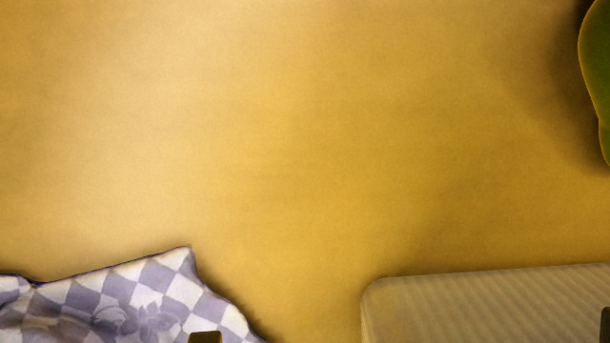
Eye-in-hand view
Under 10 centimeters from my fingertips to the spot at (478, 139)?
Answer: No.
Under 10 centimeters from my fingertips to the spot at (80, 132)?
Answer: No.
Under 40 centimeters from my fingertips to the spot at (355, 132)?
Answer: Yes.
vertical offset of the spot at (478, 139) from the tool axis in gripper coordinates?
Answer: Up 2.0 centimeters.
